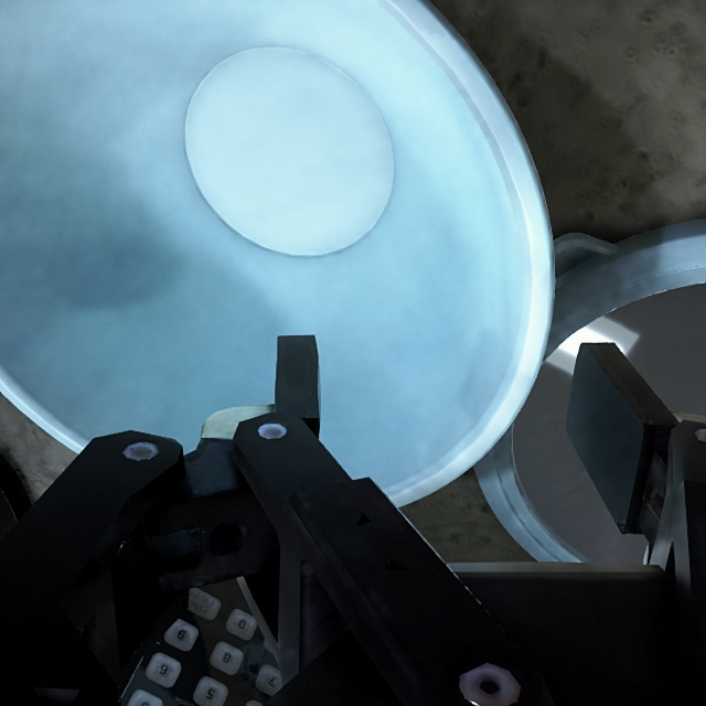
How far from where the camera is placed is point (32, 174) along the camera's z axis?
10.29 inches

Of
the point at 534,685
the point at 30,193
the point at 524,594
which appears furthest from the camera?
the point at 30,193

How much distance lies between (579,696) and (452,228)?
0.186 m

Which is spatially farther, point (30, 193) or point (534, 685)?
point (30, 193)

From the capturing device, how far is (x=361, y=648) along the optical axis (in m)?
0.088

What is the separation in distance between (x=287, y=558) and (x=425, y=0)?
0.113 metres

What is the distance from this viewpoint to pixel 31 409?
266 millimetres

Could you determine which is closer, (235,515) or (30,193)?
(235,515)

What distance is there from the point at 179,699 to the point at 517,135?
8.79 inches

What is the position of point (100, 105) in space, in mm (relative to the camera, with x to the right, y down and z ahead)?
(-80, -79, 262)

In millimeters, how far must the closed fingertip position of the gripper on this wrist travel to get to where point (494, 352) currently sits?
52

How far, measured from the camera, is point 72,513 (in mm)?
101

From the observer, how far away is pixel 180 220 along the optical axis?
11.54 inches

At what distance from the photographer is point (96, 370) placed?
28.0 cm

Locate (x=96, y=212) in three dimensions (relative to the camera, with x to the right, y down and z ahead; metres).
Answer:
(-0.087, -0.048, 0.280)

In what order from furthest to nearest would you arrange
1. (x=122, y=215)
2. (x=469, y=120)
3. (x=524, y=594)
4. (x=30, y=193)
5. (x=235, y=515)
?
1. (x=122, y=215)
2. (x=30, y=193)
3. (x=469, y=120)
4. (x=235, y=515)
5. (x=524, y=594)

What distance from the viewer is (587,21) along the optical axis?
0.230 m

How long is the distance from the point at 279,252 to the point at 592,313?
0.111 m

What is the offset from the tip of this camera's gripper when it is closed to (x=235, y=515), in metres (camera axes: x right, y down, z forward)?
(-0.035, 0.019, -0.055)

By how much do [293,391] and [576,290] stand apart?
15.4 centimetres

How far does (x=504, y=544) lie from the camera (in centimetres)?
36.3

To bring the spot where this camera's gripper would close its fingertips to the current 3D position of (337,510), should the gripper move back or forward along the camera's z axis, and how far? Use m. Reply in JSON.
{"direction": "back", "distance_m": 0.076}

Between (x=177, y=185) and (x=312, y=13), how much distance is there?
0.083 meters

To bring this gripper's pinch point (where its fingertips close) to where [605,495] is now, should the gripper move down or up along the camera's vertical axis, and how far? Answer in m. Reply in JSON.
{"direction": "down", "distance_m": 0.021}

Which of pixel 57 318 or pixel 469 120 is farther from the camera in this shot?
pixel 57 318

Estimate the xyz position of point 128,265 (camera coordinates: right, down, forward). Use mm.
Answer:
(-79, -31, 290)

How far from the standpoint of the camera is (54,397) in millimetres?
269
